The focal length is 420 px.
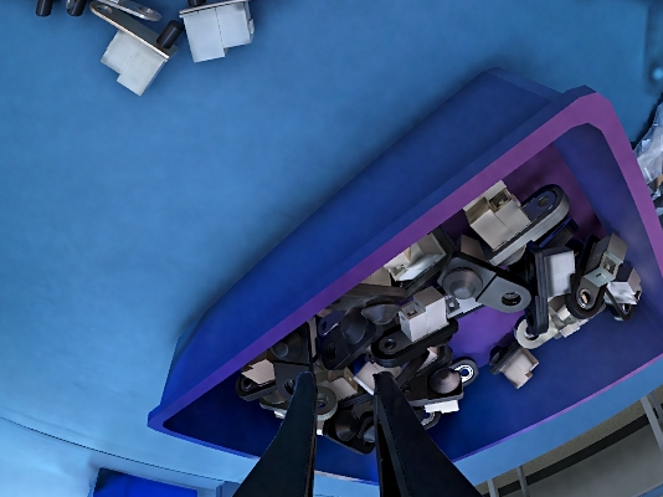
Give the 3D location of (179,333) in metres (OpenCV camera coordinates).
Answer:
(-0.096, 0.053, 0.247)

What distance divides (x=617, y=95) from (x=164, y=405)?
0.271 meters

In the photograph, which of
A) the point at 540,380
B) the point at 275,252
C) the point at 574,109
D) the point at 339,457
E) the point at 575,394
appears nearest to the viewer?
the point at 574,109

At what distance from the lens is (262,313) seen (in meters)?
0.172

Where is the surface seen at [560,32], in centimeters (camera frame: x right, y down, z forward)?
(9.3, -9.0, 13.8)

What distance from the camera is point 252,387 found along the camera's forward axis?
0.230 m

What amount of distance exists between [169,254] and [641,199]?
8.31 inches

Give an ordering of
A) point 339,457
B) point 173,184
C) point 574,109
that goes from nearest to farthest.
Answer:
point 574,109
point 173,184
point 339,457

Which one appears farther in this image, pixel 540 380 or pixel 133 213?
pixel 540 380

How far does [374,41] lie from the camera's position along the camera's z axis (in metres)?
0.142

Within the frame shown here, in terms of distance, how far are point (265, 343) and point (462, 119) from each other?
11.1cm

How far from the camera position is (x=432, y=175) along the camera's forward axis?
0.440ft

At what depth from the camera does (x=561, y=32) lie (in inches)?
5.42

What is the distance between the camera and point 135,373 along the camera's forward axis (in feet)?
0.906

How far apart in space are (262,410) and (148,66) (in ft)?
0.726

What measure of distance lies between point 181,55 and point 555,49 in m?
0.148

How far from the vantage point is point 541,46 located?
0.467 ft

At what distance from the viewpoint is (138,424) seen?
335 mm

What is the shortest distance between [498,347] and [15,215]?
1.016ft

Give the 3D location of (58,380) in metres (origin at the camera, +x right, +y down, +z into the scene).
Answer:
(-0.228, 0.105, 0.282)

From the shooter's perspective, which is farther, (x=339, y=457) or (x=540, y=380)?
(x=339, y=457)

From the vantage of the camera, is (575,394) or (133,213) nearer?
(133,213)

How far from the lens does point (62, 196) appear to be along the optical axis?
0.569 feet
